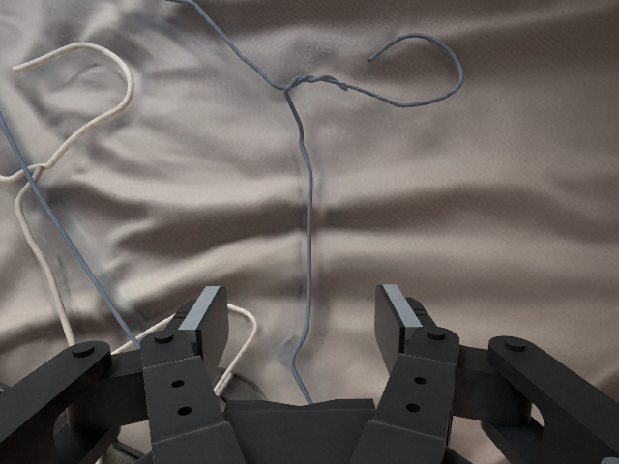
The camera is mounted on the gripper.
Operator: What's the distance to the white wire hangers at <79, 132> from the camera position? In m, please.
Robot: about 0.220 meters
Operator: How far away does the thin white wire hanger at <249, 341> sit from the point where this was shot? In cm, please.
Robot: about 20.7 centimeters
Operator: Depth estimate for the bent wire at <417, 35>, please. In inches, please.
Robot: about 9.2 inches
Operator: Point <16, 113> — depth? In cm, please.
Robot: about 23.3 centimeters
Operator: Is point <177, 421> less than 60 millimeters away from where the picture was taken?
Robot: no
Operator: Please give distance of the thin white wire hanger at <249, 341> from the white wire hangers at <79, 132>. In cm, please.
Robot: about 14.2 centimeters
